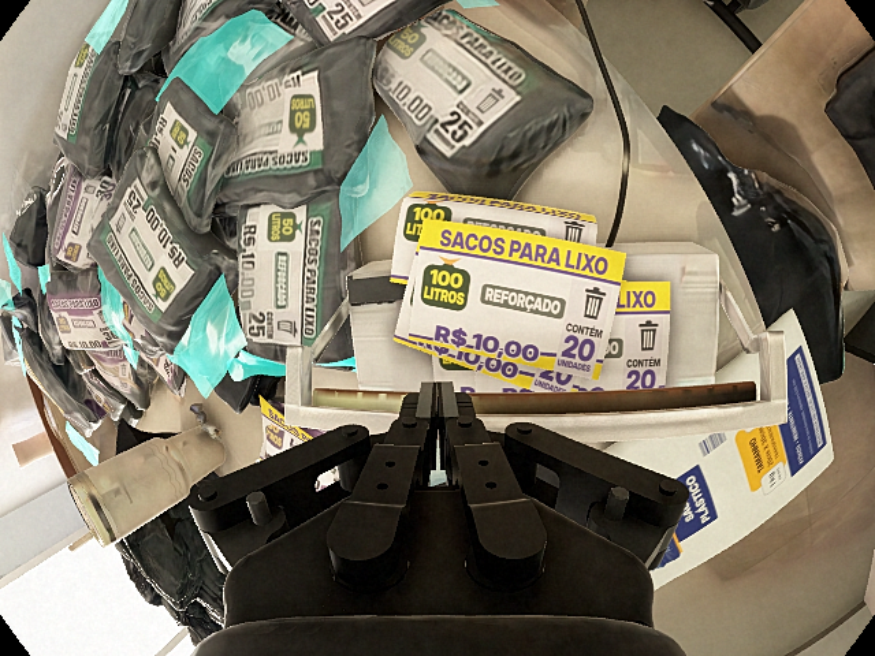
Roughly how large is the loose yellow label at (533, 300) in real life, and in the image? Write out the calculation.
Actual span ≈ 14.6 cm
Endpoints: (415, 275), (613, 317)
Apparent span = √((613 − 415)² + (317 − 275)²) = 202 px
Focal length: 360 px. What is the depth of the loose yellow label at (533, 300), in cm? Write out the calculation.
Distance = focal length × actual span ÷ apparent span = 360 × 14.6 ÷ 202 = 26.0 cm
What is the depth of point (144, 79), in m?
0.26
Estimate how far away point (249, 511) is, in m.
0.07
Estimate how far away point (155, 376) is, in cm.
48.1
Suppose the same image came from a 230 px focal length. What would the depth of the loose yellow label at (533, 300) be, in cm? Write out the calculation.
Distance = focal length × actual span ÷ apparent span = 230 × 14.6 ÷ 202 = 16.6 cm
